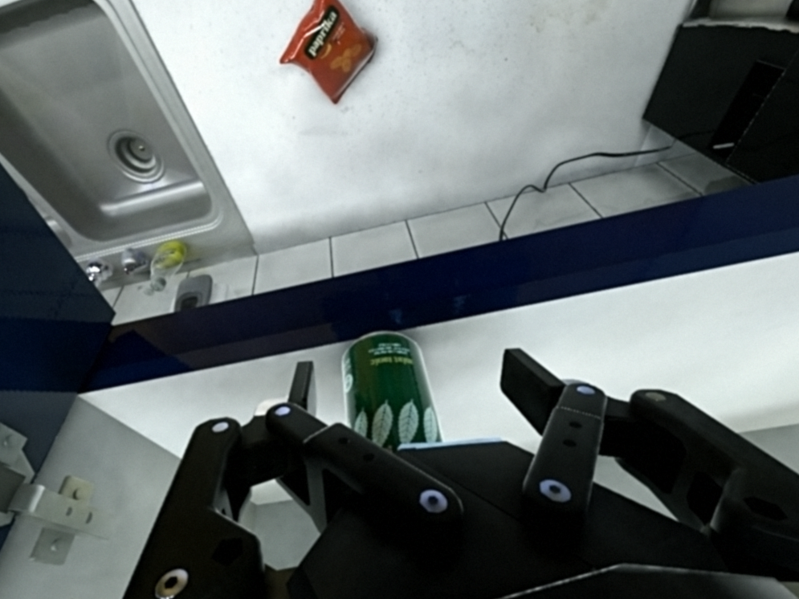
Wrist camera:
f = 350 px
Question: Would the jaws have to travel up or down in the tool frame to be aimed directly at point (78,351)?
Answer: down

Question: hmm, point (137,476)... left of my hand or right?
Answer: left

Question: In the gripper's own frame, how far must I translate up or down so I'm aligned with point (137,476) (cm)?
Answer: down 15.5 cm

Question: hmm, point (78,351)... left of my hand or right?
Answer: left

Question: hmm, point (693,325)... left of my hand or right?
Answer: right

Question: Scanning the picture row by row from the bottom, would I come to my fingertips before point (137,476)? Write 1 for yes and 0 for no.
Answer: 0

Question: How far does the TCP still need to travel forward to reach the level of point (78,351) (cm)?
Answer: about 9.5 cm

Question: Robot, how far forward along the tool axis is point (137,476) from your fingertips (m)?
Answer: about 0.101 m

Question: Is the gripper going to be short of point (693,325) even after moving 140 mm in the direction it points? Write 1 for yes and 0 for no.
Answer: 0

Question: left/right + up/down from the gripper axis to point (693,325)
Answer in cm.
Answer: right 23.7 cm / down 1.4 cm

